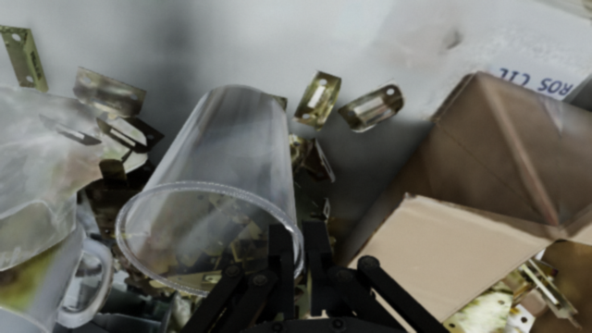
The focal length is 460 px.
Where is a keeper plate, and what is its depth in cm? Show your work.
Pixel: (95, 88)
Edges: (101, 109), (113, 78)
Size in the image = sqrt((113 - 101)^2 + (109 - 78)^2) = 33 px
Real size: about 2.0 cm
Depth = focal length * real size / size in the image = 460 * 2.0 / 33 = 27.9 cm
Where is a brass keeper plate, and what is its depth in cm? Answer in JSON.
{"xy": [28, 59], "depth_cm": 24.9}
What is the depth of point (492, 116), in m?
0.239
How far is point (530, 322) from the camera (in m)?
0.329
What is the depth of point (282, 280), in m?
0.143
